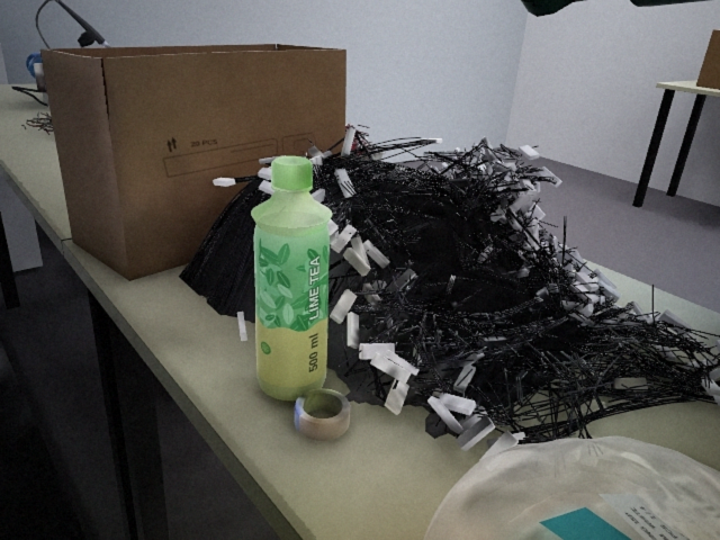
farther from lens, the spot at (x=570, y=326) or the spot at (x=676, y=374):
spot at (x=570, y=326)
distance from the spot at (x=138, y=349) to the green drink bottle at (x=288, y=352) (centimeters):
21.0
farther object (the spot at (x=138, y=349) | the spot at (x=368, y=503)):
spot at (x=138, y=349)
